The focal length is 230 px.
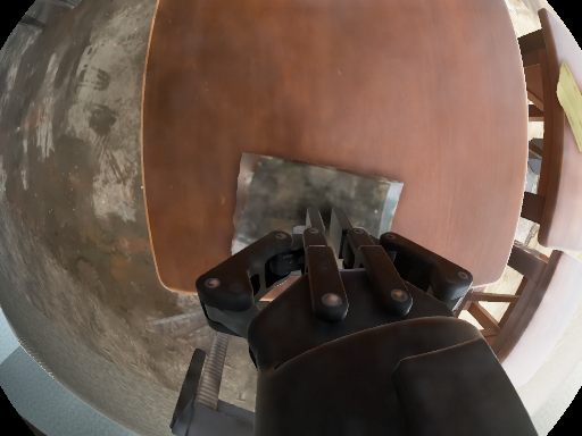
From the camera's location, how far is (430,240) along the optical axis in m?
0.185

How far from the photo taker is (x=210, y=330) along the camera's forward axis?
31.95 inches

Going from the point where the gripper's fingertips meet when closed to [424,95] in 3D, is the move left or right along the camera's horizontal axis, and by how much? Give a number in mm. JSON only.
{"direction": "right", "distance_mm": 86}

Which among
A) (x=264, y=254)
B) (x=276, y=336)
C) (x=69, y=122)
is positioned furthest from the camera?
(x=69, y=122)

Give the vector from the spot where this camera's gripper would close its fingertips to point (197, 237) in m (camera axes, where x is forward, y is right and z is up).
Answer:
(0.012, -0.105, -0.016)

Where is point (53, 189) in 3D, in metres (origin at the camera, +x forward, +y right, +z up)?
(0.676, -1.121, 0.137)

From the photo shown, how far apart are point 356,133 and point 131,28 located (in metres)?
0.969

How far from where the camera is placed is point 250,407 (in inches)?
38.32

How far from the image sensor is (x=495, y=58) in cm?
13.2

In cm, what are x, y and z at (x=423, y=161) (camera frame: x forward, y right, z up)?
(16.6, 11.0, 4.7)

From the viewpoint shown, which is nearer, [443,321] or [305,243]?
[443,321]

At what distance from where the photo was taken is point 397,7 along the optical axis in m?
0.128

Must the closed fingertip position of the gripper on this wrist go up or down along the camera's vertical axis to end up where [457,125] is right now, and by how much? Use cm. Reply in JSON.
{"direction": "up", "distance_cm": 8.3}

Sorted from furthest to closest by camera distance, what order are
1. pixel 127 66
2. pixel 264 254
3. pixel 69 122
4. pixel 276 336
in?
pixel 69 122, pixel 127 66, pixel 264 254, pixel 276 336

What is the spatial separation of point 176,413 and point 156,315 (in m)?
0.430

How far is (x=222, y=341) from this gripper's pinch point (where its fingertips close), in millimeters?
614

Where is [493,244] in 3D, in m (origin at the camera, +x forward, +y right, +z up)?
(0.187, 0.226, -0.030)

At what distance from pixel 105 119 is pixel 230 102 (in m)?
0.820

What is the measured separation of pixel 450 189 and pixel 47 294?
200.5 cm

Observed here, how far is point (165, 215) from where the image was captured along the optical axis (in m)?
0.181

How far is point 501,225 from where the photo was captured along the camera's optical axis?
7.12 inches

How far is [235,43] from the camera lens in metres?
0.142

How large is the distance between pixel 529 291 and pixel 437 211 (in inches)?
13.83

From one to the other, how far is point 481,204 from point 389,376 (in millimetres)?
228

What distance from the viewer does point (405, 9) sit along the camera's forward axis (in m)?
0.128

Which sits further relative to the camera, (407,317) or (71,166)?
(71,166)

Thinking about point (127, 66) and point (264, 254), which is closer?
point (264, 254)
